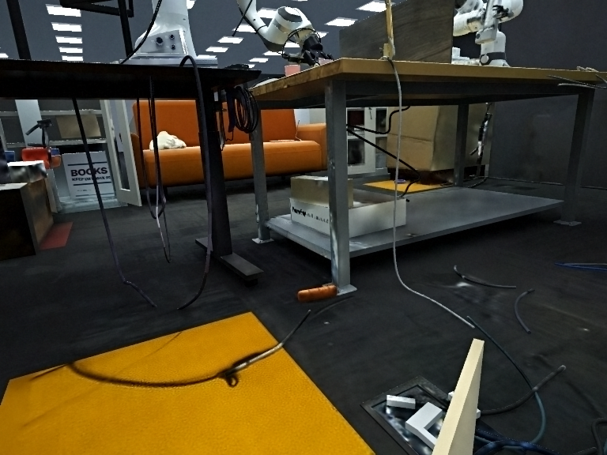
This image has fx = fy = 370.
Prompt: Please identify which of the spot at pixel (x=149, y=222) and the spot at pixel (x=30, y=287) is nearest the camera.
Response: spot at pixel (x=30, y=287)

Prompt: Can you tell me whether the spot at pixel (x=171, y=337) or the spot at pixel (x=209, y=268) is closer to the camera?
Response: spot at pixel (x=171, y=337)

Prompt: So how far away from us is the spot at pixel (x=536, y=334) in this picture in centimetres? Digits only.
Response: 95

Prompt: Which is the more faraway one, the spot at pixel (x=209, y=199) or the spot at pixel (x=444, y=10)?
Response: spot at pixel (x=444, y=10)

